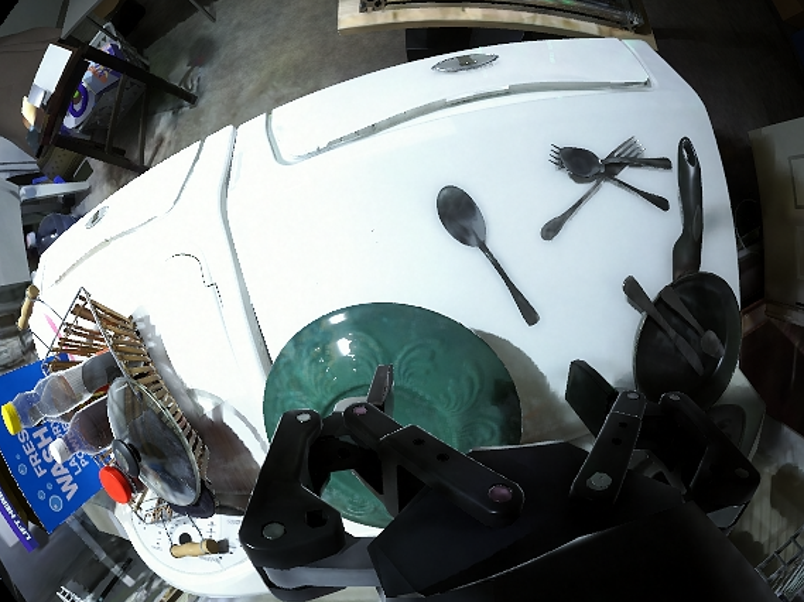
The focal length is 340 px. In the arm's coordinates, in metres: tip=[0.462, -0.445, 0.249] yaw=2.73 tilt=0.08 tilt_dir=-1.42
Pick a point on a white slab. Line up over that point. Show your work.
White slab: at (489, 64)
Where the gripper would land: (454, 299)
Error right in the image ≈ 0.053 m
Error up in the image ≈ 0.307 m
Image right, in the arm's axes = (cos(yaw), sin(yaw)) = (cos(2.73), sin(2.73)) = (-0.916, 0.400)
Image up, in the arm's axes = (-sin(yaw), cos(yaw)) = (-0.400, -0.916)
Move = error right × image right + error up × image up = 0.053 × (-0.916, 0.400) + 0.307 × (-0.400, -0.916) = (-0.171, -0.260) m
Target = tip + move = (0.462, -0.445) + (-0.171, -0.260) = (0.291, -0.705) m
Distance to move = √((-0.171)² + (-0.260)²) = 0.311 m
Already lined up (within 0.02 m)? 0.311 ≥ 0.02, so no
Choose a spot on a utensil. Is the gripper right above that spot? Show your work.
Utensil: at (556, 223)
Where the gripper would land: (454, 299)
Error right in the image ≈ 0.112 m
Error up in the image ≈ 0.085 m
Image right, in the arm's axes = (cos(yaw), sin(yaw)) = (cos(2.73), sin(2.73)) = (-0.916, 0.400)
Image up, in the arm's axes = (-sin(yaw), cos(yaw)) = (-0.400, -0.916)
Move = error right × image right + error up × image up = 0.112 × (-0.916, 0.400) + 0.085 × (-0.400, -0.916) = (-0.137, -0.033) m
Target = tip + move = (0.462, -0.445) + (-0.137, -0.033) = (0.325, -0.478) m
Distance to move = √((-0.137)² + (-0.033)²) = 0.141 m
Lined up (within 0.02 m)? 0.141 ≥ 0.02, so no
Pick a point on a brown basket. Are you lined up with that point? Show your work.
Brown basket: at (112, 344)
Where the gripper would land: (454, 299)
Error right in the image ≈ -0.427 m
Error up in the image ≈ -0.044 m
Image right, in the arm's axes = (cos(yaw), sin(yaw)) = (cos(2.73), sin(2.73)) = (-0.916, 0.400)
Image up, in the arm's axes = (-sin(yaw), cos(yaw)) = (-0.400, -0.916)
Move = error right × image right + error up × image up = -0.427 × (-0.916, 0.400) + (-0.044) × (-0.400, -0.916) = (0.409, -0.130) m
Target = tip + move = (0.462, -0.445) + (0.409, -0.130) = (0.871, -0.575) m
Distance to move = √(0.409² + (-0.130)²) = 0.429 m
Lined up (within 0.02 m)? 0.429 ≥ 0.02, so no
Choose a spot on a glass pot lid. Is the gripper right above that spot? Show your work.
Glass pot lid: at (146, 441)
Where the gripper would land: (454, 299)
Error right in the image ≈ -0.350 m
Error up in the image ≈ -0.147 m
Image right, in the arm's axes = (cos(yaw), sin(yaw)) = (cos(2.73), sin(2.73)) = (-0.916, 0.400)
Image up, in the arm's axes = (-sin(yaw), cos(yaw)) = (-0.400, -0.916)
Move = error right × image right + error up × image up = -0.350 × (-0.916, 0.400) + (-0.147) × (-0.400, -0.916) = (0.379, -0.005) m
Target = tip + move = (0.462, -0.445) + (0.379, -0.005) = (0.841, -0.450) m
Distance to move = √(0.379² + (-0.005)²) = 0.379 m
Lined up (within 0.02 m)? 0.379 ≥ 0.02, so no
